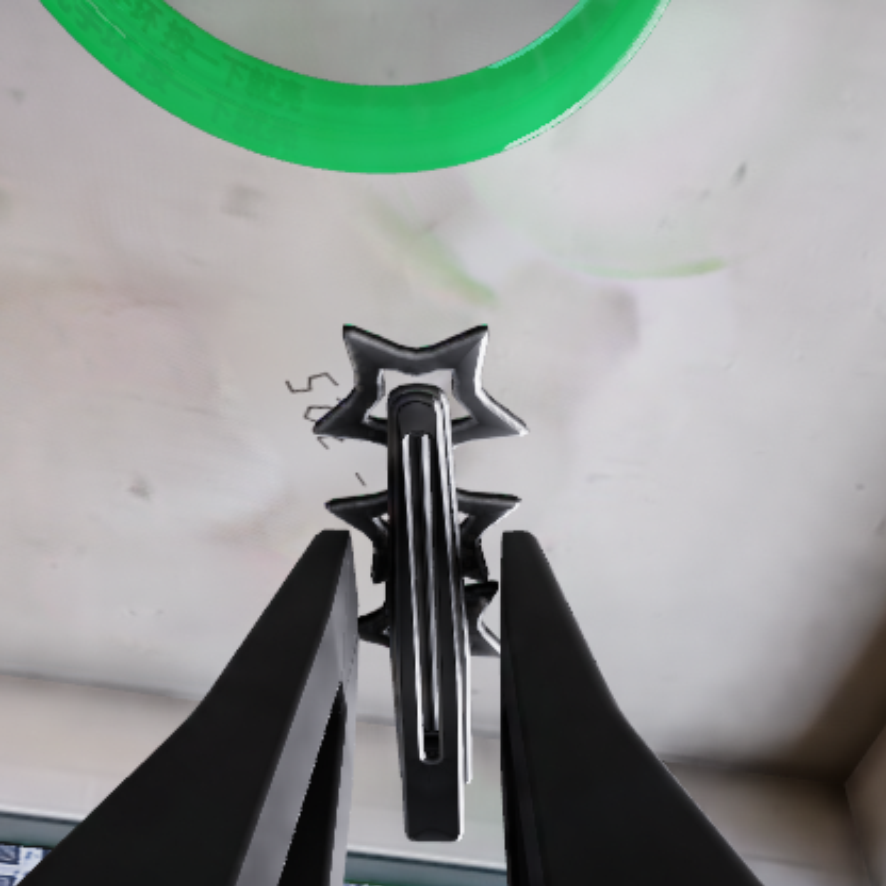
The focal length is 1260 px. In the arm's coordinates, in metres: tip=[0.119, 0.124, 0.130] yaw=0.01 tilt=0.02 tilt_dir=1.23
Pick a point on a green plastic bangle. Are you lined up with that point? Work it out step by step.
Green plastic bangle: at (214, 105)
Spot straight below the gripper: (439, 240)
Error right in the picture ≈ -0.025 m
Error up in the picture ≈ 0.028 m
Picture right, in the arm's axes = (cos(yaw), sin(yaw)) = (cos(0.01), sin(0.01)) = (1.000, 0.010)
Picture up, in the arm's axes = (-sin(yaw), cos(yaw)) = (-0.010, 1.000)
Move = error right × picture right + error up × picture up = -0.025 × (1.000, 0.010) + 0.028 × (-0.010, 1.000) = (-0.025, 0.028) m
Goal = tip + move = (0.119, 0.124) + (-0.025, 0.028) = (0.094, 0.152) m
Distance to move = √((-0.025)² + 0.028²) = 0.038 m
Lined up (within 0.02 m)? 0.038 ≥ 0.02, so no
